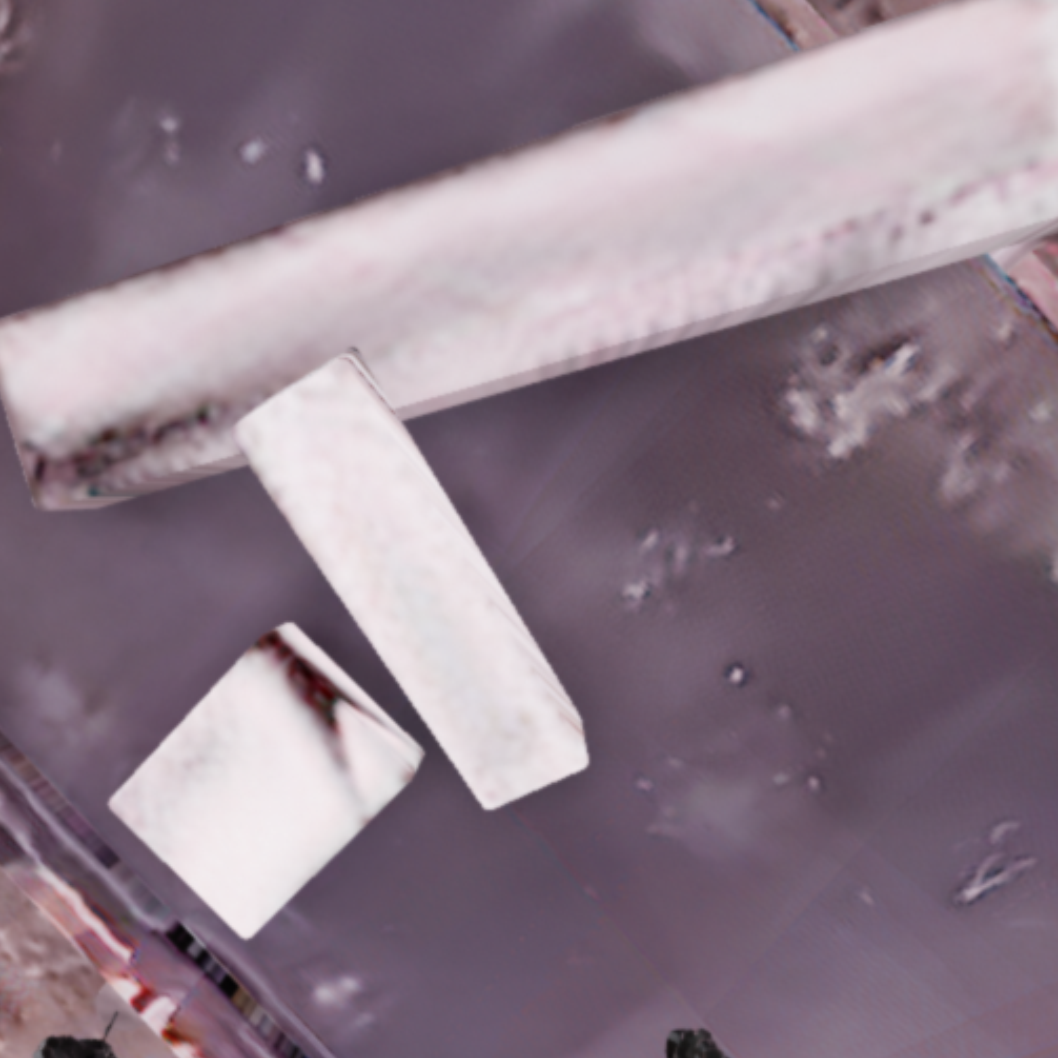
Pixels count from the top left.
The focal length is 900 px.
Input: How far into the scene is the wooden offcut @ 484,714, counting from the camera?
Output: 21.9 cm.
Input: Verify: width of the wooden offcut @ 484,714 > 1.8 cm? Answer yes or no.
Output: Yes.
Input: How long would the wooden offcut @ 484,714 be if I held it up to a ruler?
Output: 11.4 cm.
